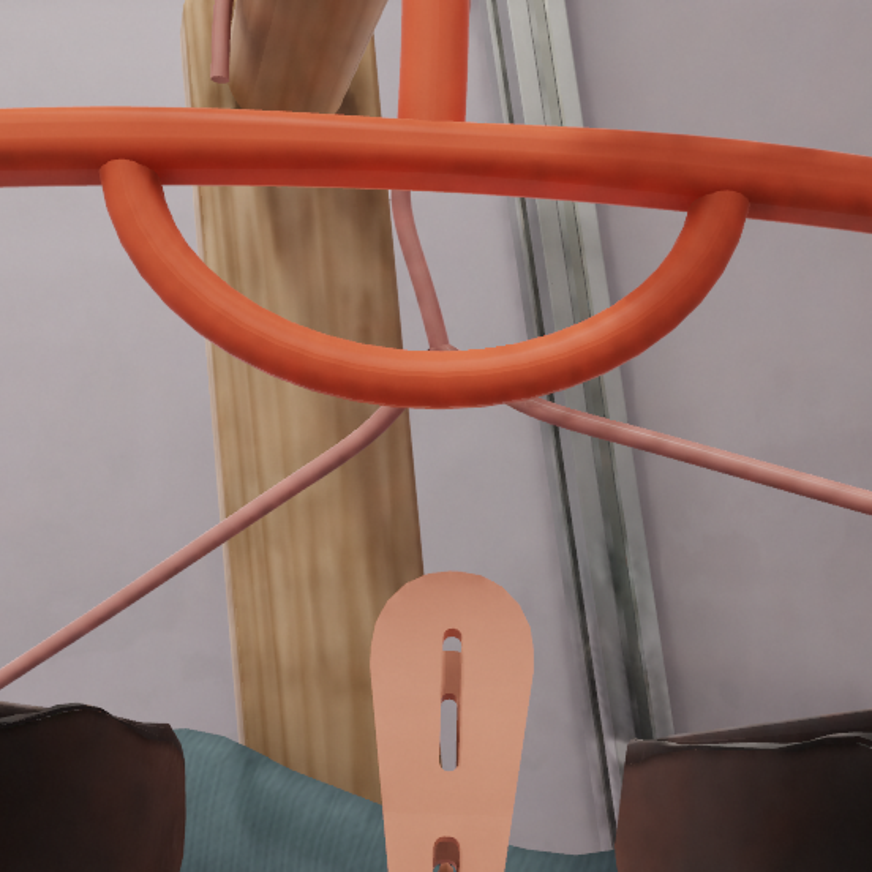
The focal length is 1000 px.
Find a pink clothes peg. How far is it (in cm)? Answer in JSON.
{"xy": [433, 825], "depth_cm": 9.8}
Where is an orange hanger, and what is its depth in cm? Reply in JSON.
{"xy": [258, 155], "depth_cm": 9.6}
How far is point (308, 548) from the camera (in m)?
0.231
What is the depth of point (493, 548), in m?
0.468
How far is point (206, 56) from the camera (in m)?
0.232
